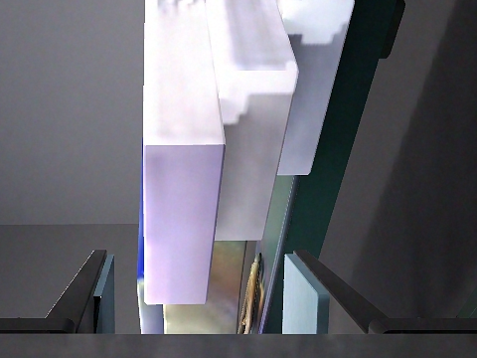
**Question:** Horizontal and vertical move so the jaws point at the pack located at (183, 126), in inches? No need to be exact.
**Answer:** left: 0; up: 2

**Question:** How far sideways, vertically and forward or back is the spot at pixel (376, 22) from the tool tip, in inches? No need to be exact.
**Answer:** right: 4; up: 4; forward: 5

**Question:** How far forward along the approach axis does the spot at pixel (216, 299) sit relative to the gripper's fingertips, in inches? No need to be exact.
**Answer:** 13

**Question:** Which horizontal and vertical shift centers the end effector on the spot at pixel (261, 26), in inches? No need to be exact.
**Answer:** right: 1; up: 4

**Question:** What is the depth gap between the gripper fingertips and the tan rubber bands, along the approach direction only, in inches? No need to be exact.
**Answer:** 10

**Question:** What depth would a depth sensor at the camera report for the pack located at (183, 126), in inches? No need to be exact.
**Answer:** 8

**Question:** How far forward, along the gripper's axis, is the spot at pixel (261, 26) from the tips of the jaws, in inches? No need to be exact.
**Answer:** 3

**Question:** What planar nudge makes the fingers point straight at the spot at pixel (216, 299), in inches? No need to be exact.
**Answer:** right: 2; down: 5

